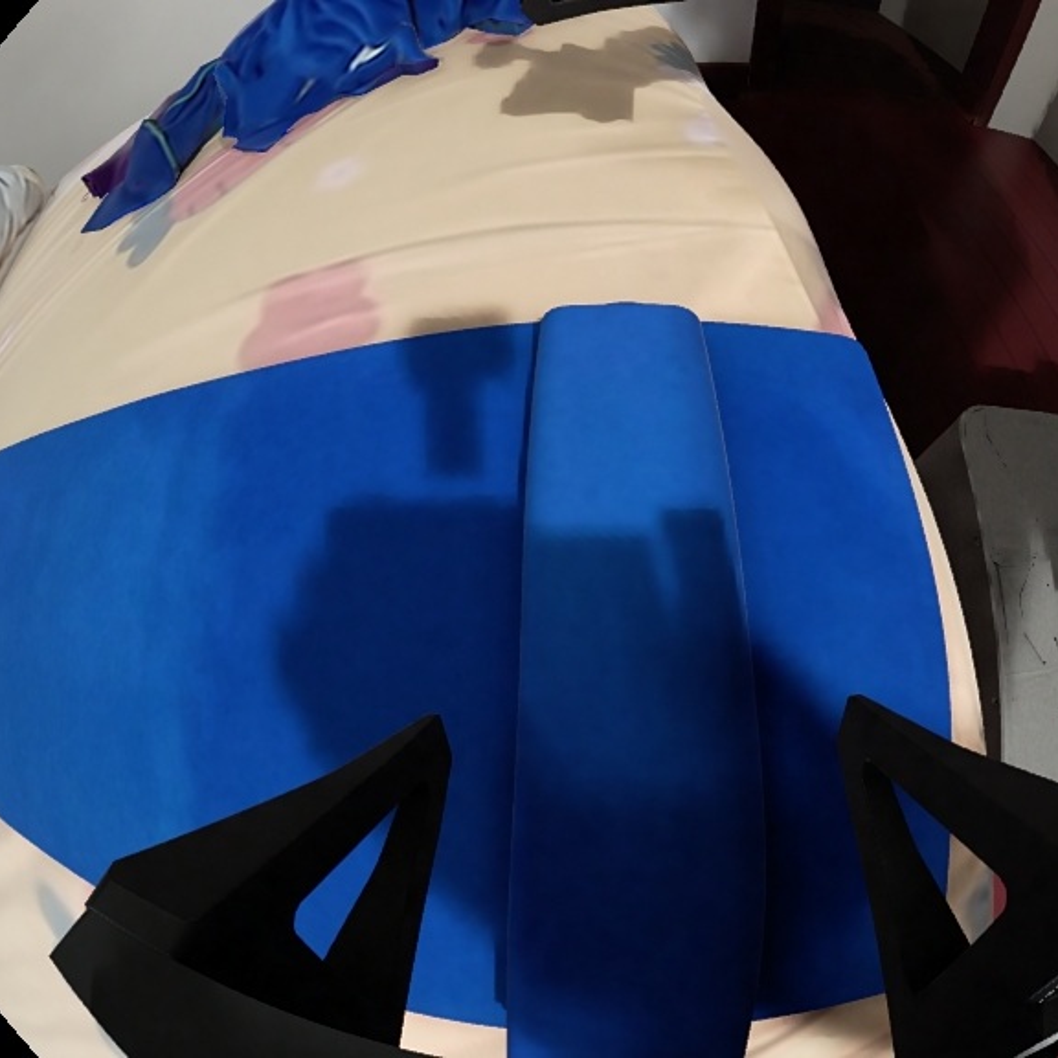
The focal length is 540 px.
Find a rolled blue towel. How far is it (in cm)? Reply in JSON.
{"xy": [640, 934], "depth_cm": 12.2}
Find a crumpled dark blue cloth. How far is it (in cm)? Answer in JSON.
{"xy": [158, 157], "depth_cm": 30.8}
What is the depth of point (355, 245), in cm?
27.1
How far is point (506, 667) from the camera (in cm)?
18.4
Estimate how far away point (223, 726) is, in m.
0.178
